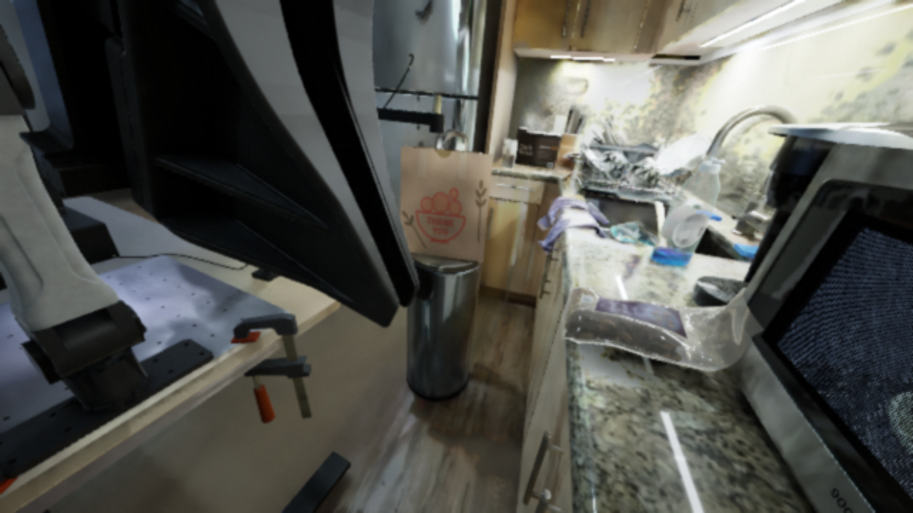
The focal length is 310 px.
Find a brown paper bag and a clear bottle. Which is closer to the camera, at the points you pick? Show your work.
Brown paper bag: pixel (434, 185), depth ≈ 98.7 cm
Clear bottle: pixel (676, 232), depth ≈ 67.2 cm
Comparison: 67.2 < 98.7
Closer to the camera: clear bottle
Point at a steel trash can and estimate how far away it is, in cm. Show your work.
Pixel: (451, 327)
Edge pixels: (406, 325), (473, 332)
Size in pixels = √((473 - 406)² + (332 - 325)²) = 67 px
Actual size ≈ 27.0 cm
Depth = focal length × actual size / size in pixels = 310 × 27.0 / 67 = 124.9 cm
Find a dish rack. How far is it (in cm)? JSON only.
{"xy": [616, 188], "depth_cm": 138.7}
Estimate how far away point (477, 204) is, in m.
0.990
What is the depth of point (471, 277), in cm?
108.9
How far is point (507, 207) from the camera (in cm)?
173.4
